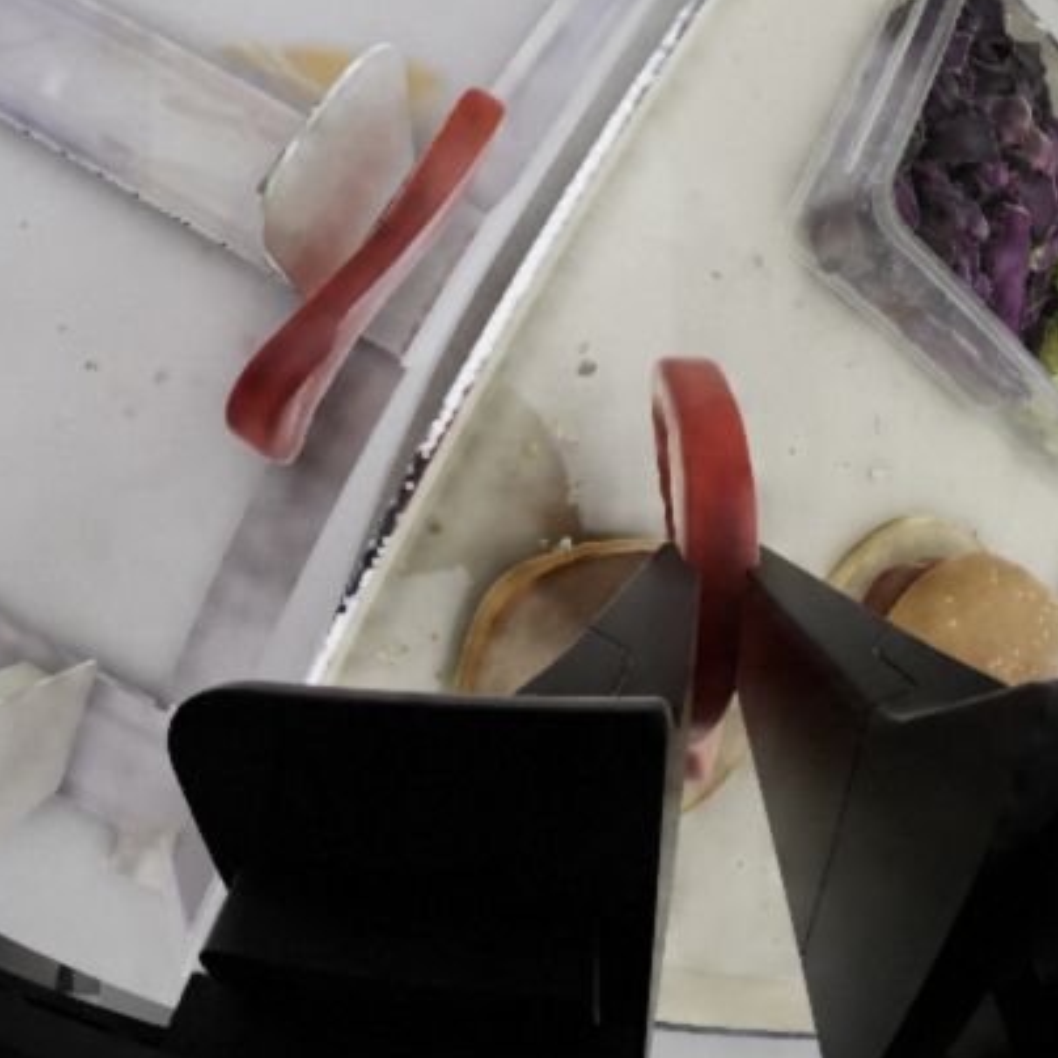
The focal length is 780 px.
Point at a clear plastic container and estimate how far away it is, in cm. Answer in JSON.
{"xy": [946, 331], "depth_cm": 20.3}
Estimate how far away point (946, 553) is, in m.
0.236
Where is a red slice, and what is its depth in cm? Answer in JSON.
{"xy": [294, 386], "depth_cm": 12.3}
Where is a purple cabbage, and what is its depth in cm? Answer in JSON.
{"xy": [954, 221], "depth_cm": 20.0}
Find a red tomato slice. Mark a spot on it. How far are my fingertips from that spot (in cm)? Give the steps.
Where the fingertips would meet: at (706, 577), depth ≈ 11.2 cm
Red tomato slice: at (713, 430), depth ≈ 10.3 cm
Ahead = object depth − fingertip depth = 10.3 − 11.2 = -0.9 cm
Right of the fingertips ≈ 0.0 cm
Down from the fingertips ≈ -2.1 cm
Total distance = √(ahead² + right² + down²) = √((-0.9)² + 0.0² + (-2.1)²) = 2.3 cm
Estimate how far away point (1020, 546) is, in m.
0.264
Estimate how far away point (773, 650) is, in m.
0.084
